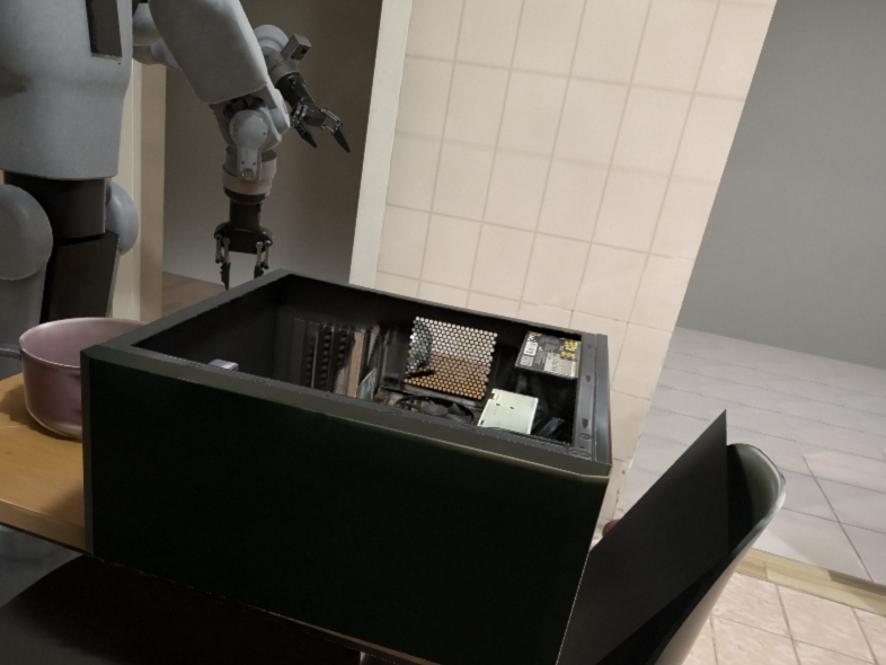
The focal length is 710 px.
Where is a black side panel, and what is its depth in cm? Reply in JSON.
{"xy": [614, 595], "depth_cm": 94.3}
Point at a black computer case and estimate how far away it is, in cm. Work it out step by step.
Position in the image: (251, 495)
Opposite edges: (80, 373), (597, 522)
Apparent size = sqrt((597 - 80)^2 + (522 - 373)^2) = 538 px
True size: about 40.3 cm
Distance = focal length * true size / apparent size = 710 * 40.3 / 538 = 53.2 cm
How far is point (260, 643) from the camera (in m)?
0.720
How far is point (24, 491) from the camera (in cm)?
69.7
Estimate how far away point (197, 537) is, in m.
0.579
